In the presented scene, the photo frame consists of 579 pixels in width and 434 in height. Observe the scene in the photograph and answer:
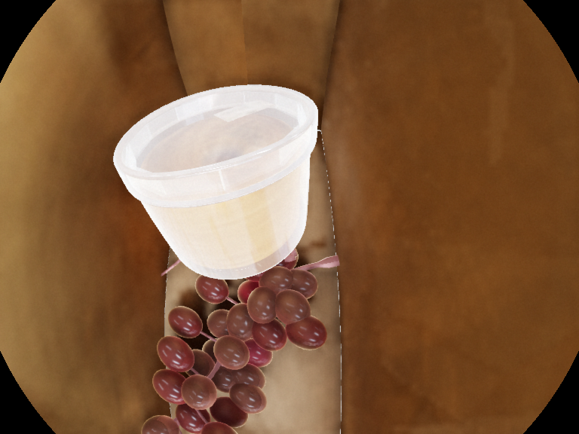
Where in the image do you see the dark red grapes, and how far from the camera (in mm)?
[263,301], 98 mm

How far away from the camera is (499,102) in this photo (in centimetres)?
2.3

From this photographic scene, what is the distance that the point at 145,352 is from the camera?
0.277ft

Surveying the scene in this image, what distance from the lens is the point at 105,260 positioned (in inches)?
2.66

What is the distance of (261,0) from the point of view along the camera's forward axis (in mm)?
61

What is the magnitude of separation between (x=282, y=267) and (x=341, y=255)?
4.0 centimetres

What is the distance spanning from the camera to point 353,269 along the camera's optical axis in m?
0.108

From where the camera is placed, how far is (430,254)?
5.0cm

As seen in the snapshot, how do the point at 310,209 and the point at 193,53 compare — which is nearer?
the point at 193,53

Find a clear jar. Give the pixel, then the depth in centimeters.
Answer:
(245, 224), 7.3 centimeters

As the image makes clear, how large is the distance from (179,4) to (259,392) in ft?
0.661

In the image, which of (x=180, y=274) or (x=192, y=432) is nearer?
(x=192, y=432)

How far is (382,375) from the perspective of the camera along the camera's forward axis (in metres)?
0.066

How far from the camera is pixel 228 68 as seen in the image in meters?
0.101

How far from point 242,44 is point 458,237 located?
114 mm

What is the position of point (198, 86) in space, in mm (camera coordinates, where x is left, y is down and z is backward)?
(64, -91, -126)

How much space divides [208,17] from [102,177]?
0.289ft

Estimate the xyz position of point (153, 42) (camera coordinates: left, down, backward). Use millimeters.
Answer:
(73, -94, -75)

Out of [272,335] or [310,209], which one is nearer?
[272,335]
